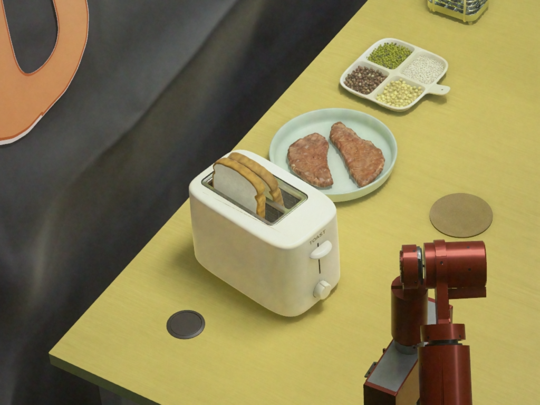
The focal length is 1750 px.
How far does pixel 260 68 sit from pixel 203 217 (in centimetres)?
59.7

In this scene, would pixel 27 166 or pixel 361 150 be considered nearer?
pixel 27 166

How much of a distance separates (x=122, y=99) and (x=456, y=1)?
737 mm

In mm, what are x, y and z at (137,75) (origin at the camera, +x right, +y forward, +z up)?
(-205, 2708, 197)

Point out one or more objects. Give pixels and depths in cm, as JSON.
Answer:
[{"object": "brown round coaster", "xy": [463, 219], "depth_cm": 277.8}, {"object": "white divided tray", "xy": [435, 89], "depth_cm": 298.0}, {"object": "brown steak", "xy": [307, 154], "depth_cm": 288.2}, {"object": "white toaster", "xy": [282, 261], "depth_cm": 255.4}]

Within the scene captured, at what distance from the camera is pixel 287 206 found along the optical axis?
104.50 inches

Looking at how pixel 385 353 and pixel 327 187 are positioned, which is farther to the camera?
pixel 327 187

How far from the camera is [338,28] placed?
336.1cm

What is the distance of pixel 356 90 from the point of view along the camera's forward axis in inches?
118.14

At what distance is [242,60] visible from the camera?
3087mm

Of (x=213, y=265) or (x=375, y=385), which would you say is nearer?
(x=375, y=385)

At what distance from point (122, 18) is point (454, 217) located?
611 mm

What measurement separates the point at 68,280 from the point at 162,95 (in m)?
0.328

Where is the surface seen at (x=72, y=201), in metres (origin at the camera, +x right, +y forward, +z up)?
(-0.299, 2.660, 0.002)

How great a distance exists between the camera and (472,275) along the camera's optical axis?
2001 millimetres

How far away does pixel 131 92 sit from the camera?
269.6 centimetres

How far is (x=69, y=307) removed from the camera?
282.6 centimetres

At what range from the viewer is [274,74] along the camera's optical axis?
10.554 feet
